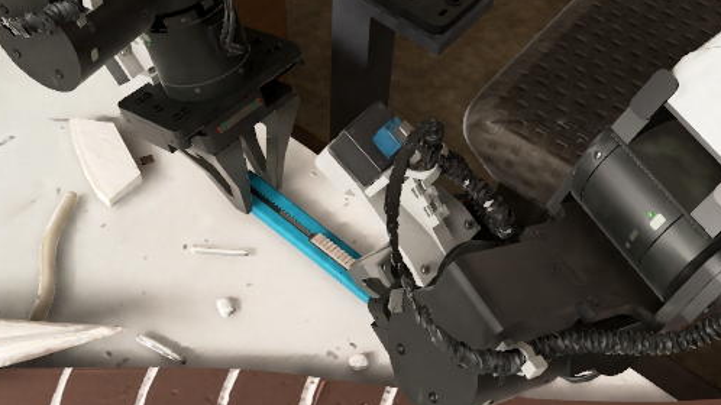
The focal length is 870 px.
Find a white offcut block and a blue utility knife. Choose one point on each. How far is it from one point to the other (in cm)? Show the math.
White offcut block: at (106, 169), depth ≈ 59.7 cm
Blue utility knife: at (338, 262), depth ≈ 57.1 cm
Offset across the image ≈ 17.2 cm
Depth offset = 59.7 - 57.1 = 2.6 cm
Distance = sqrt(offset across the image^2 + depth offset^2) = sqrt(17.2^2 + 2.6^2) = 17.4 cm
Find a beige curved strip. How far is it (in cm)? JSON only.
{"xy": [48, 271], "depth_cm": 55.2}
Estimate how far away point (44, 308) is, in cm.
53.9
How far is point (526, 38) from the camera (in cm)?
150.1
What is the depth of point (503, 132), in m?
0.678
